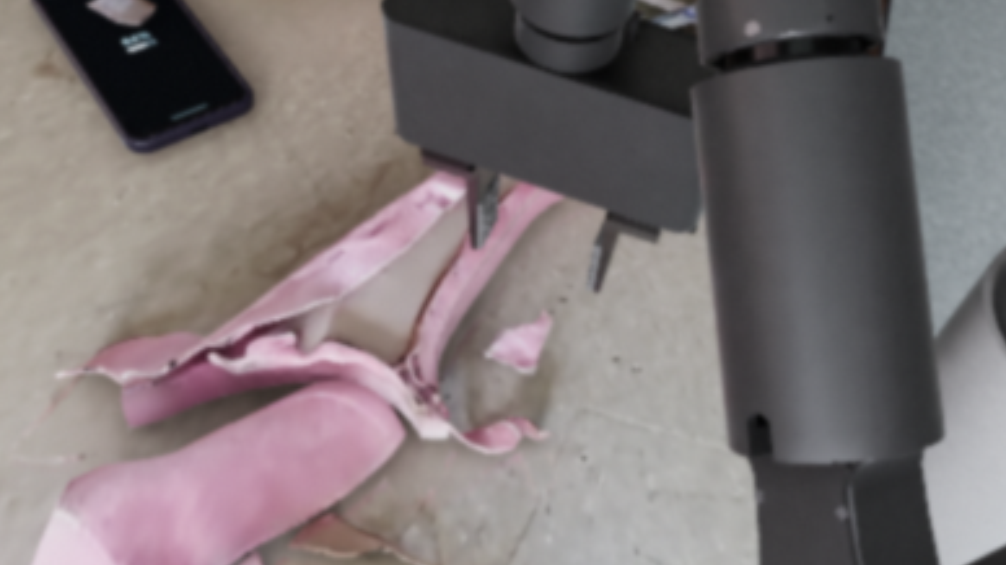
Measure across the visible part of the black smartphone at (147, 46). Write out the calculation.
True span ≈ 8.8 cm
Edge pixels: (86, 87), (195, 15)
Span in the image = √((195 - 86)² + (87 - 15)²) = 131 px
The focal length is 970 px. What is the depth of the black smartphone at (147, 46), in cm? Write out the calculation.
Depth = focal length × true span / span in the image = 970 × 8.8 / 131 = 65.2 cm
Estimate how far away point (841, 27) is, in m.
0.253
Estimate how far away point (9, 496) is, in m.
0.463
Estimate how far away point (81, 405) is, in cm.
49.5
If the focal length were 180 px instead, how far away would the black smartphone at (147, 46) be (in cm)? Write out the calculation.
Depth = focal length × true span / span in the image = 180 × 8.8 / 131 = 12.1 cm
